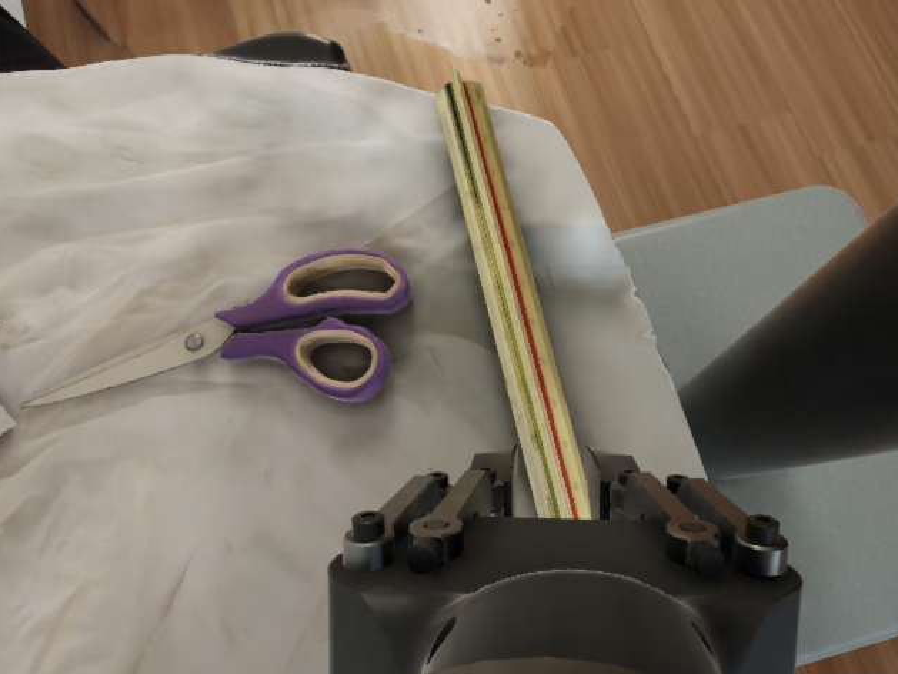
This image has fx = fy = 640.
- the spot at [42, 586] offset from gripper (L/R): left: 23.3cm
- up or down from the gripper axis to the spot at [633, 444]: down
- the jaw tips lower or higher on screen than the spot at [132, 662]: higher
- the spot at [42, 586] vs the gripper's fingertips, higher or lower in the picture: lower
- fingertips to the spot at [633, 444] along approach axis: 7.1cm
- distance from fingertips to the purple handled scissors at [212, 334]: 18.9cm
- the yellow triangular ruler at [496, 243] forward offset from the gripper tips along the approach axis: 7.0cm
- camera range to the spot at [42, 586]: 29.6cm
